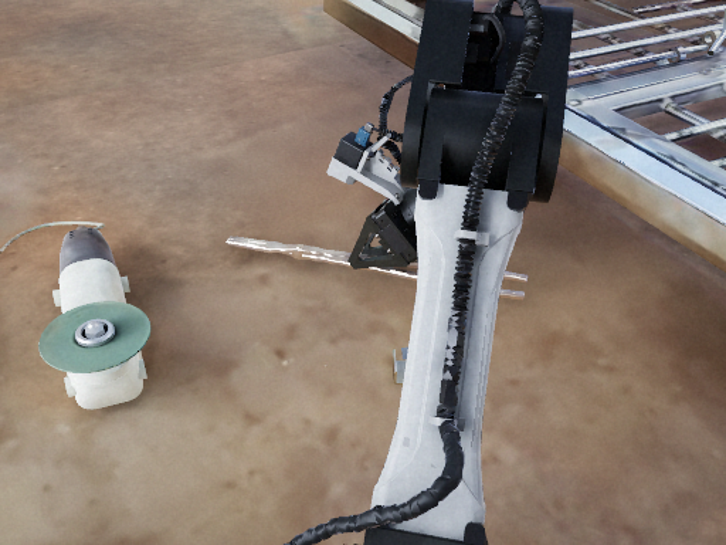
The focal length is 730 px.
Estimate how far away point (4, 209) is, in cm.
93.7
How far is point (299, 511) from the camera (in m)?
0.59
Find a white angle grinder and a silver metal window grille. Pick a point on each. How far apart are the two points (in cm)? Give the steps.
White angle grinder: pixel (107, 368), depth ≈ 59.2 cm
Silver metal window grille: pixel (614, 161), depth ≈ 80.9 cm
Offset across the image ≈ 53.0 cm
Depth offset = 80.9 − 59.2 = 21.7 cm
Distance = √(offset across the image² + depth offset²) = √(53.0² + 21.7²) = 57.3 cm
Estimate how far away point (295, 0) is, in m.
1.68
